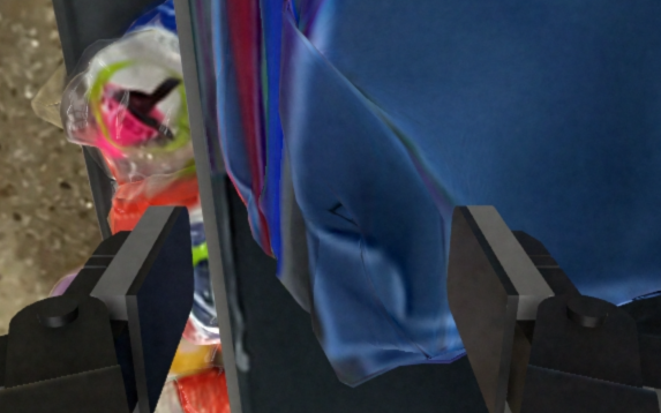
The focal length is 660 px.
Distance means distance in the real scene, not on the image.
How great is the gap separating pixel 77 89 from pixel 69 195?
0.872ft

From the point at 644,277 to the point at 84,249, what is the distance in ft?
2.45

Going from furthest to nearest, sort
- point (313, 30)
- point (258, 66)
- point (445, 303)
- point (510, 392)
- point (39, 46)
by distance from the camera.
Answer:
point (39, 46) → point (258, 66) → point (445, 303) → point (313, 30) → point (510, 392)

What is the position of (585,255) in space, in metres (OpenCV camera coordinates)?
(0.091, 0.017, 0.239)

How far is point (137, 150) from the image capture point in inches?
24.81

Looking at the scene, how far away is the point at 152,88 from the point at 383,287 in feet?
1.51

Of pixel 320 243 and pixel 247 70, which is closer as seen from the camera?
pixel 320 243

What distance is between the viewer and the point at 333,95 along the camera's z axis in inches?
6.78

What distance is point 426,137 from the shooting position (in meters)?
0.19

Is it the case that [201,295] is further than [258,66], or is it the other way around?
[201,295]

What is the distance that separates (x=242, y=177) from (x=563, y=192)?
5.83 inches

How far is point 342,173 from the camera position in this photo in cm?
18.2

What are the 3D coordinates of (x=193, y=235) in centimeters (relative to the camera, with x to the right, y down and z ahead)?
(-12.0, 2.6, 57.8)

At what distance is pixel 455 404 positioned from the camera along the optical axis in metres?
0.47

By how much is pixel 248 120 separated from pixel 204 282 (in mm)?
306

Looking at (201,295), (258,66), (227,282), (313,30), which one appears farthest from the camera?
(201,295)

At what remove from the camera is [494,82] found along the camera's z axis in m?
0.19

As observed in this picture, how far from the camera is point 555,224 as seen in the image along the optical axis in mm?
226

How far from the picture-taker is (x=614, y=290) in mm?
254

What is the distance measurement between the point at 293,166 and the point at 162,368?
0.262 ft

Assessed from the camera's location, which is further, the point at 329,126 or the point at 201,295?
the point at 201,295

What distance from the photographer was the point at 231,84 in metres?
0.30

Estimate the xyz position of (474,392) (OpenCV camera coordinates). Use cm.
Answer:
(10.3, 13.3, 47.6)
